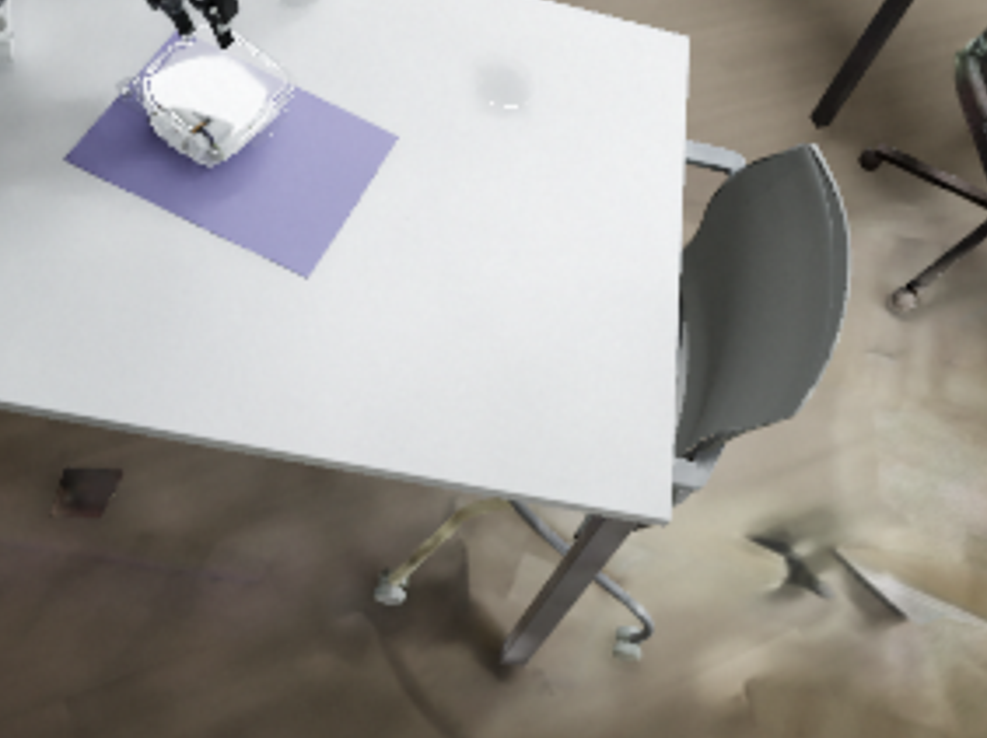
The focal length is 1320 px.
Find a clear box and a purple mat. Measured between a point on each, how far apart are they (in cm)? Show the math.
Clear box: pixel (204, 110), depth ≈ 160.7 cm
Purple mat: pixel (313, 180), depth ≈ 169.1 cm
Offset across the image ≈ 13.7 cm
Depth offset = 169.1 − 160.7 = 8.4 cm
Total distance = √(offset across the image² + depth offset²) = √(13.7² + 8.4²) = 16.1 cm
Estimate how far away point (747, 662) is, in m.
2.329
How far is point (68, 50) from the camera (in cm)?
168.9
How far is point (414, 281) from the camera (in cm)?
166.0
